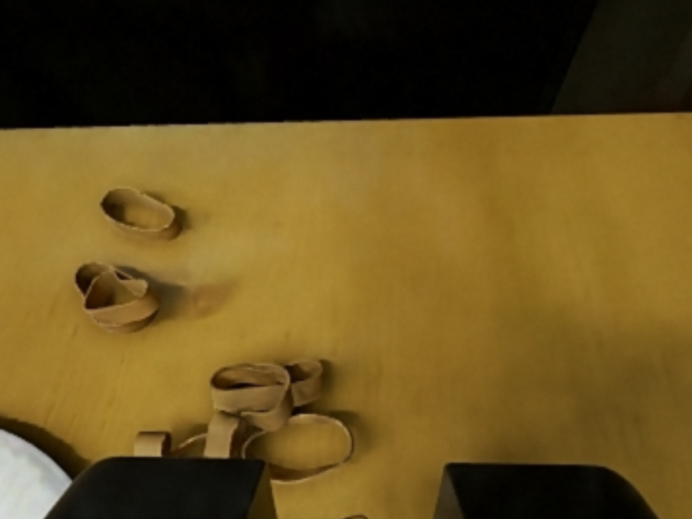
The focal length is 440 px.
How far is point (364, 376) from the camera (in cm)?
22.9
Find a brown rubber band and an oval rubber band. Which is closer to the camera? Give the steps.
Brown rubber band: pixel (154, 236), depth ~ 26.6 cm
Oval rubber band: pixel (311, 418), depth ~ 20.7 cm
Depths: 20.7 < 26.6
Answer: oval rubber band
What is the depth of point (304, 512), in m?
0.200
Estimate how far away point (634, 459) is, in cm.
20.6
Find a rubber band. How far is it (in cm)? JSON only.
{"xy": [265, 399], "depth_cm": 20.7}
